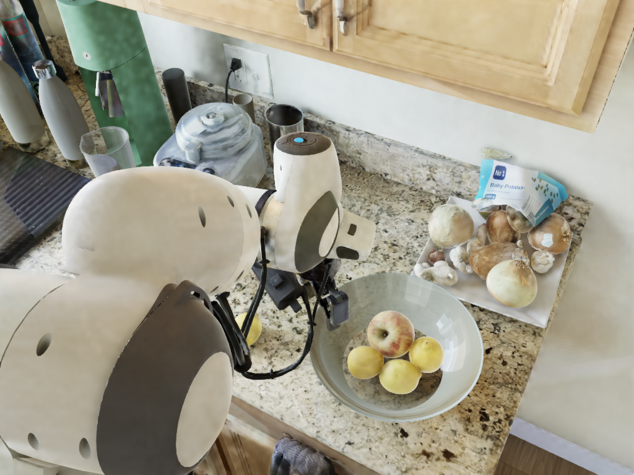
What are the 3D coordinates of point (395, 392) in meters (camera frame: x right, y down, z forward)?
(0.134, 0.265, 1.014)

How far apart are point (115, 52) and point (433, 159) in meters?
0.726

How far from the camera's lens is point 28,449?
33.4 cm

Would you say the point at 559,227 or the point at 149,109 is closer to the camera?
the point at 559,227

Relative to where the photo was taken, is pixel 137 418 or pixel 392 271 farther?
pixel 392 271

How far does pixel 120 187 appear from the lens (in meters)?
0.389

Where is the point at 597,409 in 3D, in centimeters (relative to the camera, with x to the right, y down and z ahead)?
(77.7, 47.5, 164.4)

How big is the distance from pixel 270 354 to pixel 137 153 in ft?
2.232

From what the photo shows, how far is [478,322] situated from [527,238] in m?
0.251

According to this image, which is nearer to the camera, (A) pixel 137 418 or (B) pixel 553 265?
(A) pixel 137 418

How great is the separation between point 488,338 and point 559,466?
100.0cm

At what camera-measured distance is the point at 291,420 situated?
1.024 m

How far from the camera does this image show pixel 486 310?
1158mm

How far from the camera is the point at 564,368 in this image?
5.250 ft

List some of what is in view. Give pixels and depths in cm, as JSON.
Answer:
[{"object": "onion", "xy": [444, 229], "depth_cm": 119.2}, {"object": "garlic bulb", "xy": [462, 258], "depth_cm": 118.7}, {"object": "yellow lemon", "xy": [370, 365], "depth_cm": 101.5}, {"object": "grey bottle", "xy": [23, 107], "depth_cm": 145.8}]

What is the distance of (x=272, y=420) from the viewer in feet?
3.688

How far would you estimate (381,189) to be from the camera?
140.1 cm

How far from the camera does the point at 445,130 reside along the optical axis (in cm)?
127.3
